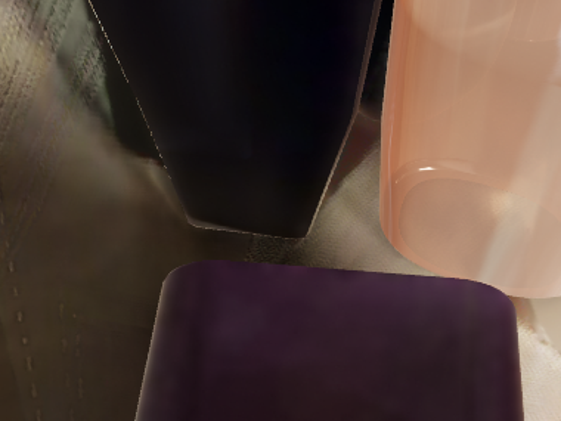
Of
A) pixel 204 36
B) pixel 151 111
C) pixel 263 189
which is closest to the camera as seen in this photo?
pixel 204 36

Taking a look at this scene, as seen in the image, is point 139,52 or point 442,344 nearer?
point 442,344

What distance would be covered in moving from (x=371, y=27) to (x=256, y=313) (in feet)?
0.22

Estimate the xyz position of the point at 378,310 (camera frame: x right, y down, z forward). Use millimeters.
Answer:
(12, 12, 95)

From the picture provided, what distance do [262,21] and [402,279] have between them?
0.06m

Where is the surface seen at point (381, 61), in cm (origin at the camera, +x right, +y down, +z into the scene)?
(2.5, -3.6, 19.4)

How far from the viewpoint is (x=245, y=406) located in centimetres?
8.9

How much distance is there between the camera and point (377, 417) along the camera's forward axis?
0.289 ft

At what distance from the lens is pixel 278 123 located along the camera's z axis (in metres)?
0.16

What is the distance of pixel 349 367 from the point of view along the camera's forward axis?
9.1cm

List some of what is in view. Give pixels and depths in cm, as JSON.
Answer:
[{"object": "pink bottle", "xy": [518, 108], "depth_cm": 13.5}]

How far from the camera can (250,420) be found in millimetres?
88

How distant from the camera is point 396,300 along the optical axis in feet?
0.31

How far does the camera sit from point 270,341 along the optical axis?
0.305 feet

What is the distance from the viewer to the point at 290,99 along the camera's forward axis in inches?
6.14

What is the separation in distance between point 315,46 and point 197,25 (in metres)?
0.02

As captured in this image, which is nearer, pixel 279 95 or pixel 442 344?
pixel 442 344
